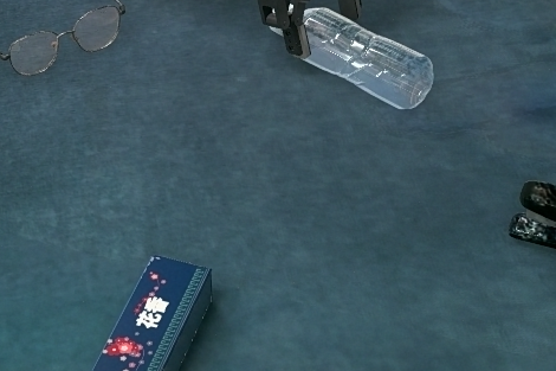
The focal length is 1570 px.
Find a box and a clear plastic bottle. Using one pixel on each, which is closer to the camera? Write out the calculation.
Box: pixel (183, 299), depth ~ 127.3 cm
Clear plastic bottle: pixel (382, 69), depth ~ 147.7 cm
Depths: 127.3 < 147.7
Answer: box
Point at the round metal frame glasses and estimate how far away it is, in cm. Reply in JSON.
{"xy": [30, 58], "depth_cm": 153.6}
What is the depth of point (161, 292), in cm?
127.9
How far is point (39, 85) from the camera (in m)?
1.545
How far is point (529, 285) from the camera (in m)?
1.326
